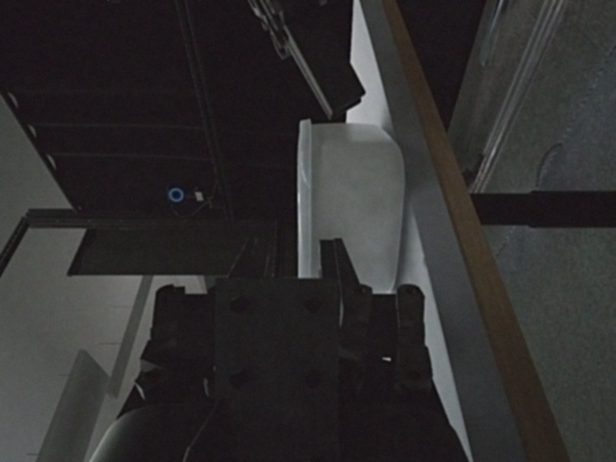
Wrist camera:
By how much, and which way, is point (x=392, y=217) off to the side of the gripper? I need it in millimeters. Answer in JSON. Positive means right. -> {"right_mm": 57}
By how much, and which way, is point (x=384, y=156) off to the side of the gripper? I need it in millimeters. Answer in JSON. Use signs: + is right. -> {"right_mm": 51}
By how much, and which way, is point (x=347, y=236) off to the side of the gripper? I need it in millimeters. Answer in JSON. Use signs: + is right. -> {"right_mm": 30}
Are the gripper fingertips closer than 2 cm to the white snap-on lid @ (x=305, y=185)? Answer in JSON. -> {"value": false}
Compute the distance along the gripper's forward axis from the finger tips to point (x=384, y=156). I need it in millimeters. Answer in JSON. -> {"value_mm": 37}
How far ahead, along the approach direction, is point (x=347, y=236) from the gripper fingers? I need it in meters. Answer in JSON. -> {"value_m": 0.025}
